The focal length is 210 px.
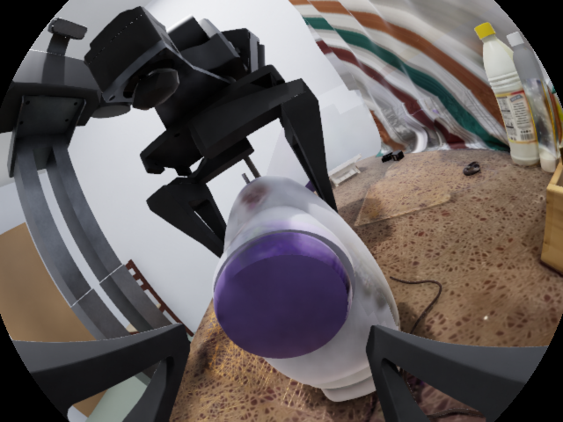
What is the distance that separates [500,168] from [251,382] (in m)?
0.539

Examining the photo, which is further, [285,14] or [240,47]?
[285,14]

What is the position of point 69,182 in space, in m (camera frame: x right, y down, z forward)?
(-0.431, -0.058, 0.259)

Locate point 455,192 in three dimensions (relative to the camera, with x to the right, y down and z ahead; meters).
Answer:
(0.318, -0.035, 0.283)

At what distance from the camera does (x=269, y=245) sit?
0.061m

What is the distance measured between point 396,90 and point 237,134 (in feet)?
2.410

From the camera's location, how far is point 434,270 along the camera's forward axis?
19.1cm

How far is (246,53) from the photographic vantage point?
0.265 m

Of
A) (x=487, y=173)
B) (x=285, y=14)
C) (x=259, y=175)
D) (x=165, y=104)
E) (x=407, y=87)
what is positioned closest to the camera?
(x=165, y=104)

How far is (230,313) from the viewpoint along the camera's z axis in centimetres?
6.3

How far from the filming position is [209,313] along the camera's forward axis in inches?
15.46

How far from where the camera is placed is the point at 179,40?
0.101 metres

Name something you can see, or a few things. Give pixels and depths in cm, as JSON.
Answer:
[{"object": "white mini sewing machine", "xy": [280, 308], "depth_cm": 6.1}]

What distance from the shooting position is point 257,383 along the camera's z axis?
0.178 m

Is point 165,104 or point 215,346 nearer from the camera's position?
point 165,104

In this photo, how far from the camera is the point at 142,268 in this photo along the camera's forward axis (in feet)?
4.977

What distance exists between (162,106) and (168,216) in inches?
2.52

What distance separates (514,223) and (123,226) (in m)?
2.079
